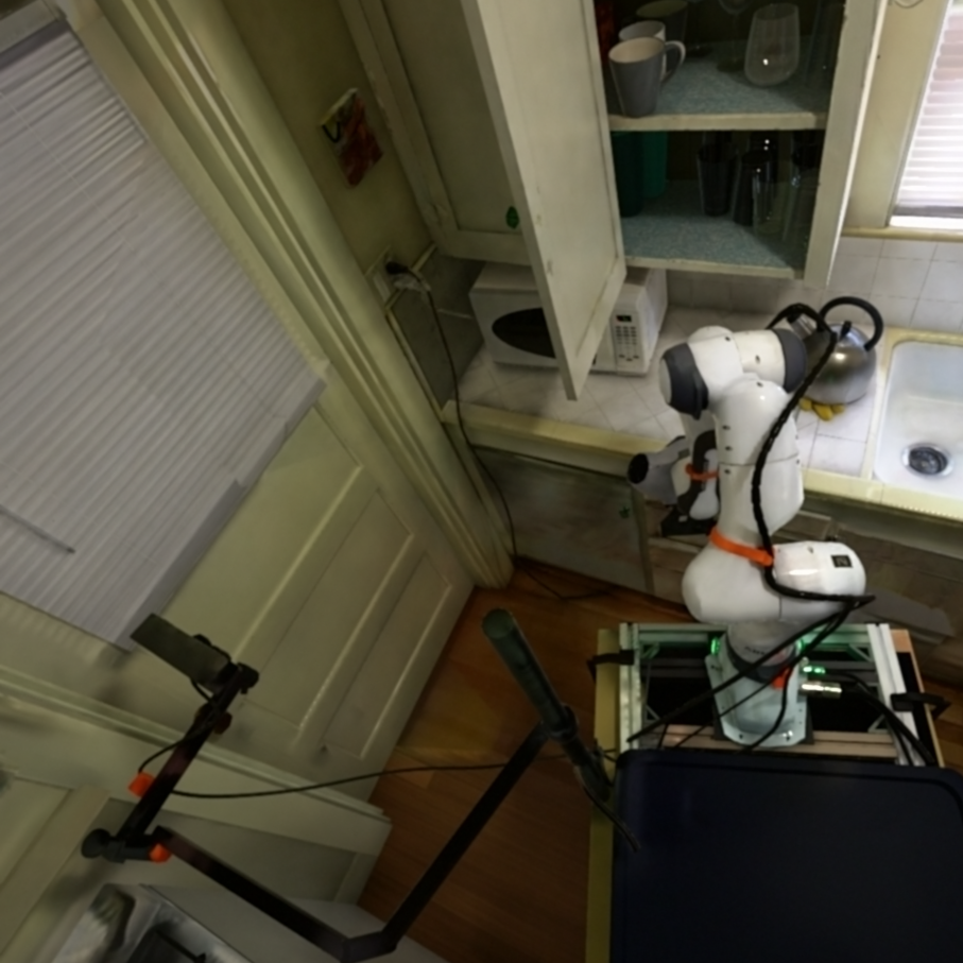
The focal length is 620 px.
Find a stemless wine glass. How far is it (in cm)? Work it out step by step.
Location: (768, 29)
Edges: (747, 44), (799, 44)
Size in pixels = 799 − 747 = 52 px
Real size ≈ 8.6 cm
Distance = focal length × real size / size in pixels = 620 × 8.6 / 52 = 102.5 cm
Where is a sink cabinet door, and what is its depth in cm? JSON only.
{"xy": [934, 604], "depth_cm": 153.8}
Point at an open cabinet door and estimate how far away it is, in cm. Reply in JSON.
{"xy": [537, 66], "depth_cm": 85.3}
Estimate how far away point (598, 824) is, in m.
1.112
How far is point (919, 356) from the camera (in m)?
1.595
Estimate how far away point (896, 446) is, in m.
1.592
